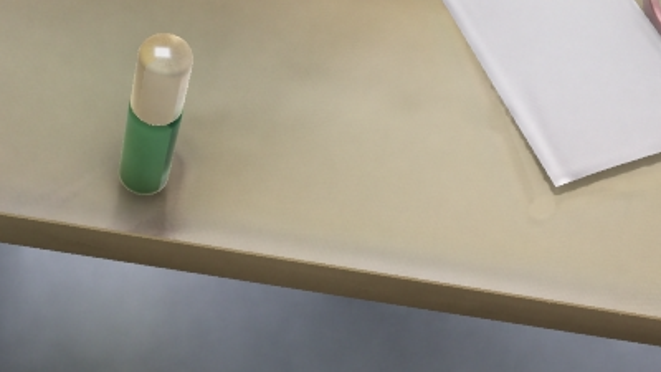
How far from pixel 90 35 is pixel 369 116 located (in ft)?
0.405

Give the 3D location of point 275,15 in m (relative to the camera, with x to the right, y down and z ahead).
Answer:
(-0.024, -0.075, 0.527)

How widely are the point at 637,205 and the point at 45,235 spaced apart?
0.812ft

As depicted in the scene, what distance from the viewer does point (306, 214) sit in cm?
48.0

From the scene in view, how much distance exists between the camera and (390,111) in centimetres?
51.5

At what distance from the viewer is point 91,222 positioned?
45.6cm

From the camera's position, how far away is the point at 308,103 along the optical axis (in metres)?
0.508

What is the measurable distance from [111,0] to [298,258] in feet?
0.468

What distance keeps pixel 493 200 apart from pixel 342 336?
31.19 inches

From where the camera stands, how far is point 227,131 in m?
0.491

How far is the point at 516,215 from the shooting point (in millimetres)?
503

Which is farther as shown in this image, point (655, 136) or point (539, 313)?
point (655, 136)

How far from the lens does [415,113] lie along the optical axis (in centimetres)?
51.8

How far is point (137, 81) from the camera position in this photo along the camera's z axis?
1.340ft

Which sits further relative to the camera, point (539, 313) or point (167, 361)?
point (167, 361)

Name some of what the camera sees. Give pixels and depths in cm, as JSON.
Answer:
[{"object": "green small bottle", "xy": [136, 171], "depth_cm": 45.1}, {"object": "thin ring", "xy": [656, 22], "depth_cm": 56.8}]

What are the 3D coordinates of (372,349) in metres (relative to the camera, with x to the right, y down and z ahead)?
(0.044, 0.173, 1.279)
